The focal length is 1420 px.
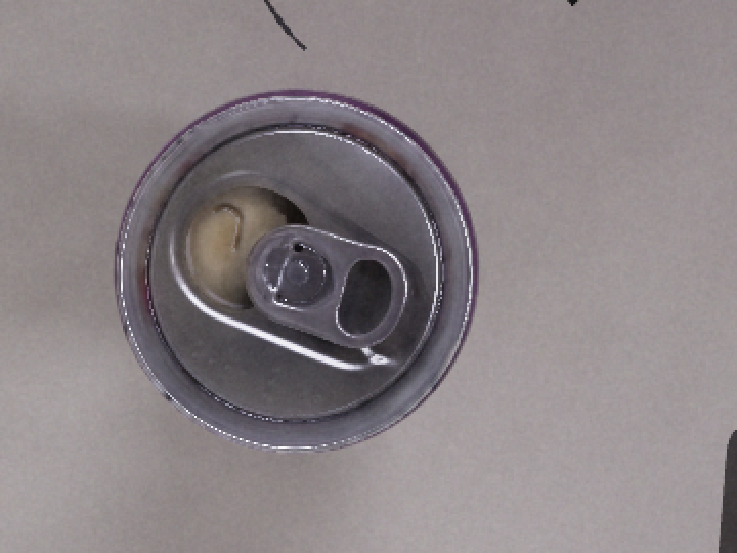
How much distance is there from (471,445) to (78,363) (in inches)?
4.10

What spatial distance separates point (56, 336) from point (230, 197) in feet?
0.54

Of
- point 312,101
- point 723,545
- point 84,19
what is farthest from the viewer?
point 84,19

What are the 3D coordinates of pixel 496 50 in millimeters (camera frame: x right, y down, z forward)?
(33, -58, 365)

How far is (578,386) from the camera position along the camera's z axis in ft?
1.21

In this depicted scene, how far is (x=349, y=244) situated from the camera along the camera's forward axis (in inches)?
8.28

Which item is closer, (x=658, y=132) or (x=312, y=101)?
(x=312, y=101)

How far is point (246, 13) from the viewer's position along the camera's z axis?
36.3cm

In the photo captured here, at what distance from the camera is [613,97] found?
367 mm

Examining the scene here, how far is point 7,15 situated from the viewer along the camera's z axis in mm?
361

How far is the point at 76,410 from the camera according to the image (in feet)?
1.20

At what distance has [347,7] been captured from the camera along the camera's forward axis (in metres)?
0.36

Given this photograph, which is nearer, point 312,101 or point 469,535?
point 312,101

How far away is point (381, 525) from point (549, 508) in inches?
1.72

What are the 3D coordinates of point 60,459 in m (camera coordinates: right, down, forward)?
(-0.080, 0.048, 0.367)

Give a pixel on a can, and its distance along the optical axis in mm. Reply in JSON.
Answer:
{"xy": [281, 343], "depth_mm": 213}

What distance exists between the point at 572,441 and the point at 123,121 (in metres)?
0.14

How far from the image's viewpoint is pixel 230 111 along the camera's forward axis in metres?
0.21
